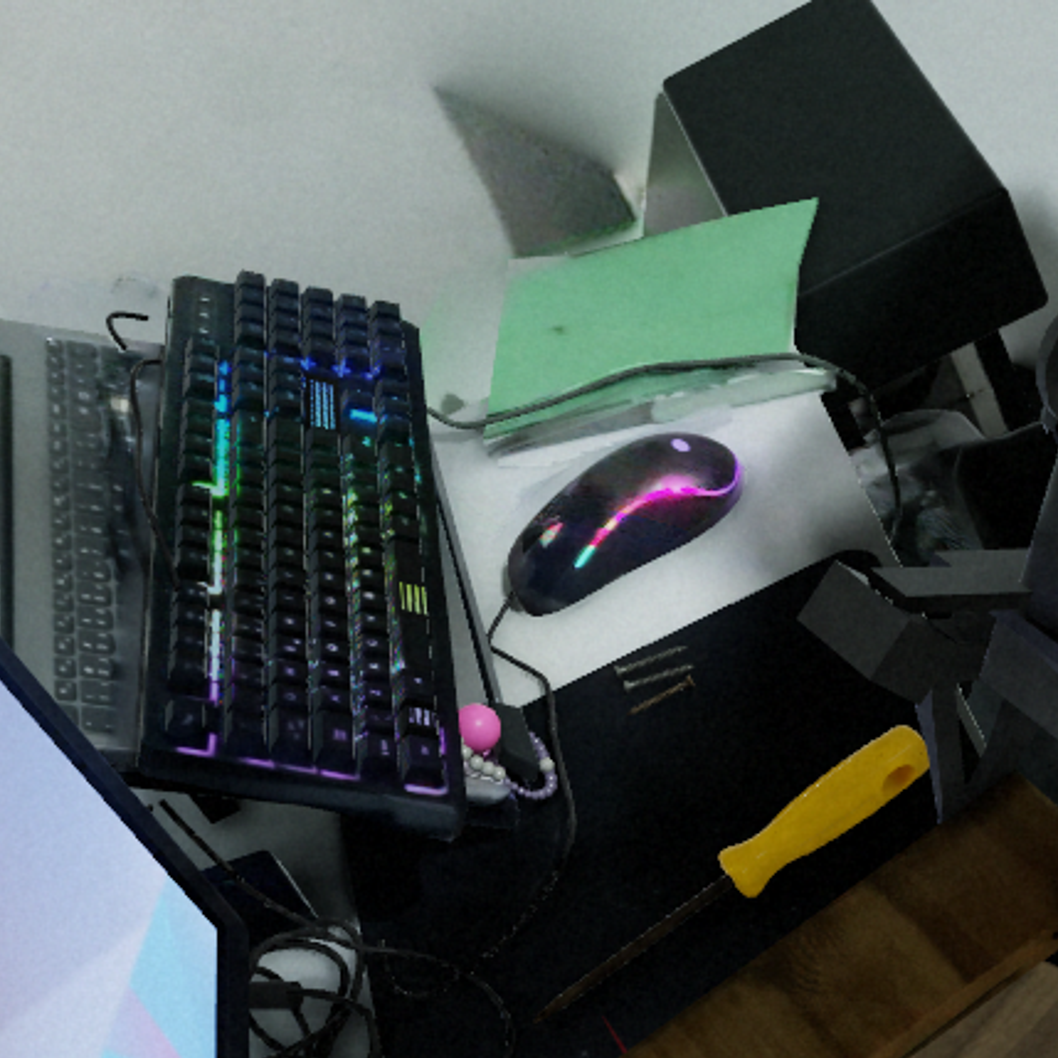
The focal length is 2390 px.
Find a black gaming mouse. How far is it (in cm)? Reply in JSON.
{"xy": [568, 541], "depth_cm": 127.5}
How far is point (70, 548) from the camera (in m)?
1.23
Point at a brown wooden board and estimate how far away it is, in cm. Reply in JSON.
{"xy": [842, 972], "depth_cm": 81.9}
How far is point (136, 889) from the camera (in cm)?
103.0
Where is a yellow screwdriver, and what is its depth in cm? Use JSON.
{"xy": [906, 750], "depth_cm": 107.2}
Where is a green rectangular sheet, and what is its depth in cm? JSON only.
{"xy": [711, 292], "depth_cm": 141.4}
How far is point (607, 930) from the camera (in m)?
1.12
